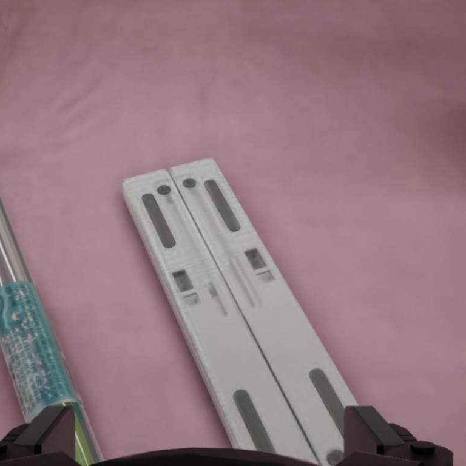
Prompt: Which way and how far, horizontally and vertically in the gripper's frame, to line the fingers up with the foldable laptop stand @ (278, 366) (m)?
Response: Right by 0.033 m, down by 0.012 m.

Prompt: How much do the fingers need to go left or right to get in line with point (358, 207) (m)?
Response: Right by 0.091 m.

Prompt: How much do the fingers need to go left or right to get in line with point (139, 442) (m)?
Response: Left by 0.034 m.

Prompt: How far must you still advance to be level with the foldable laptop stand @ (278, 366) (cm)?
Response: Approx. 15.9 cm.

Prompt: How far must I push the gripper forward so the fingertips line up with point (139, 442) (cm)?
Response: Approx. 14.9 cm.

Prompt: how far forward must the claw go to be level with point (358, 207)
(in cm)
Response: Approx. 25.5 cm.

